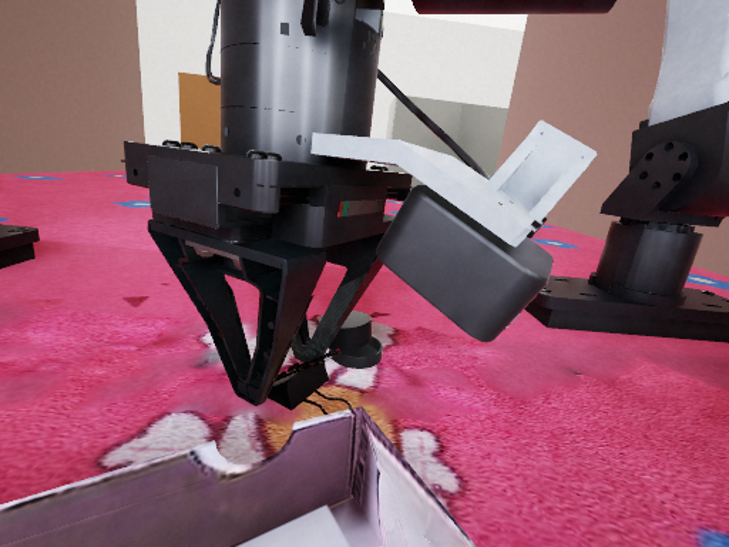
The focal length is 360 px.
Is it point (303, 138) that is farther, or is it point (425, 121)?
point (425, 121)

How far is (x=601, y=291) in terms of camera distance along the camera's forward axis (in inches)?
12.17

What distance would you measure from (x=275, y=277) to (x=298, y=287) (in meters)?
0.01

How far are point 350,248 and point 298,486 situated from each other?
9.6 cm

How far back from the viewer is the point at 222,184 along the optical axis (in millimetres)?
96

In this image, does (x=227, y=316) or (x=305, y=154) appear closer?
(x=305, y=154)

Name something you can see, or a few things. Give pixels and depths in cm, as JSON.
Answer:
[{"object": "black binder clip", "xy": [289, 388], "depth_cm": 15.7}]

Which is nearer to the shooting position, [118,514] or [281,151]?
[118,514]

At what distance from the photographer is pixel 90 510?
3.17 inches

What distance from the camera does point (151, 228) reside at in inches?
5.14

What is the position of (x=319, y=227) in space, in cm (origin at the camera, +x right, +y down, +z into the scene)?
(-1.4, -1.5, 11.3)

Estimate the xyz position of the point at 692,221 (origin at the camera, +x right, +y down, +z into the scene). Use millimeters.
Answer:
(259, -41, 283)

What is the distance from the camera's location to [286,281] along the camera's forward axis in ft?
0.35

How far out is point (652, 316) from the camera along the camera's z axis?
0.29m

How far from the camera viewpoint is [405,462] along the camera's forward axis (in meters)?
0.09

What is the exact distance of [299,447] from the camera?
4.15 inches

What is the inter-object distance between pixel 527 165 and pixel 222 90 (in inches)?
4.14
